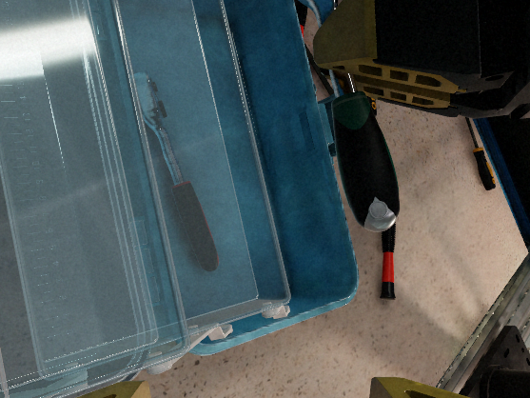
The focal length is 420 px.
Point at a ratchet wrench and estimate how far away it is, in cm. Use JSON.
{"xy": [360, 168], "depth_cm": 18.0}
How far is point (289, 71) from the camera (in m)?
0.331
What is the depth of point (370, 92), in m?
0.211
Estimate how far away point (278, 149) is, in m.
0.353
